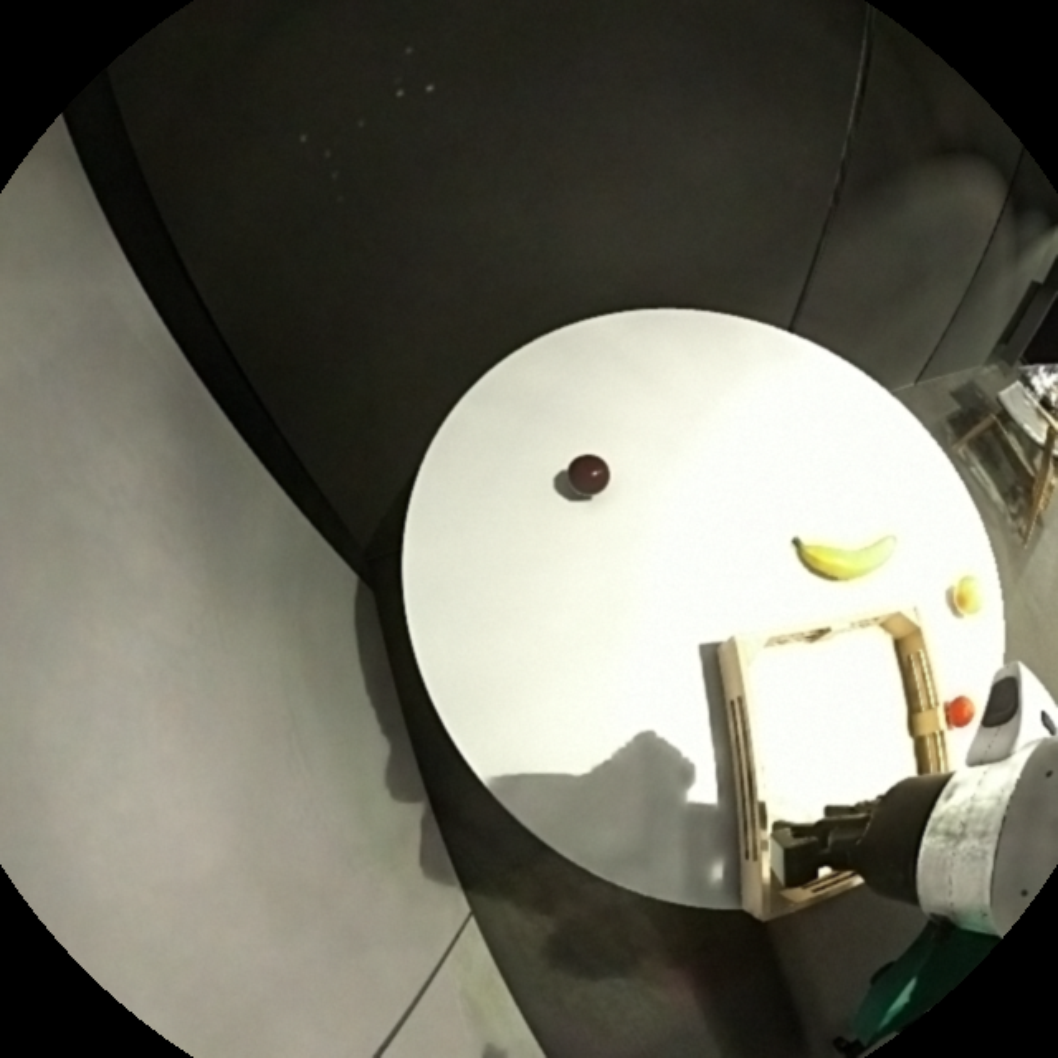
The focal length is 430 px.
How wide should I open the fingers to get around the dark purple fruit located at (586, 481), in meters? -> 0.052 m.
